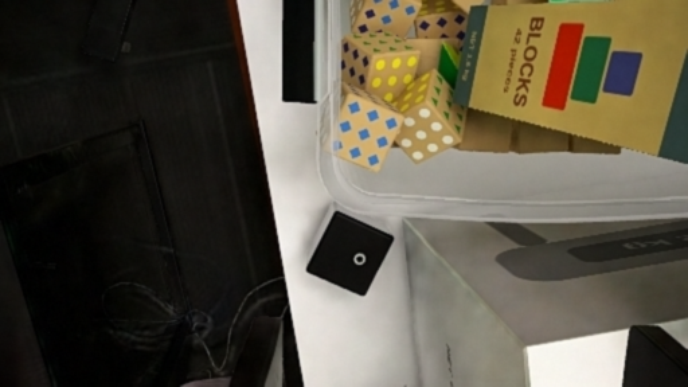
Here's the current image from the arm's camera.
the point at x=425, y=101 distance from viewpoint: 22 in
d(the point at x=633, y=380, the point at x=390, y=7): 20 in
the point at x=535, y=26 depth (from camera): 18 in
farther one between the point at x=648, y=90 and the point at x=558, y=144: the point at x=558, y=144
